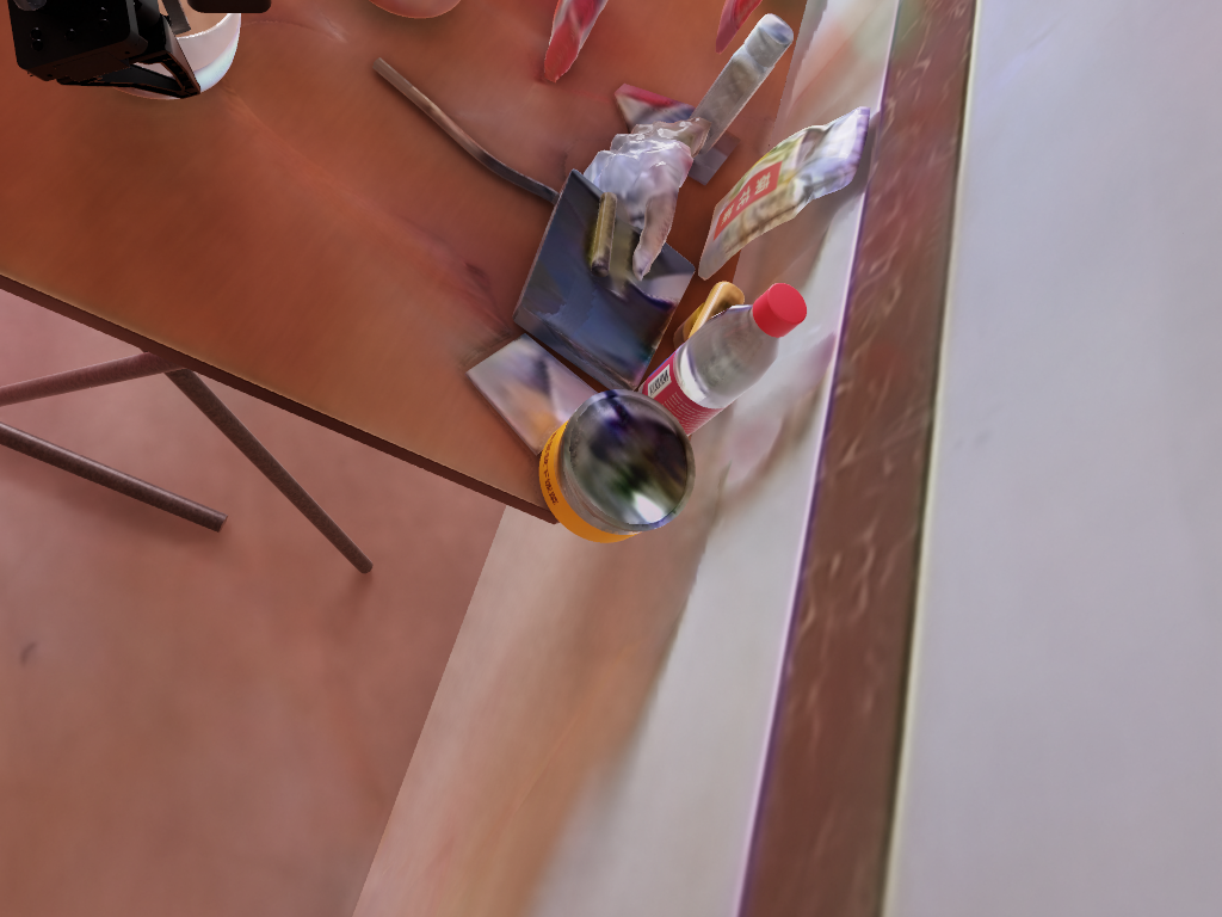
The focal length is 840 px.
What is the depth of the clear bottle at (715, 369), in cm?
58.6
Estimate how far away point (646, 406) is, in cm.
59.4
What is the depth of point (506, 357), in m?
0.620
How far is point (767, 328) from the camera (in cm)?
53.1
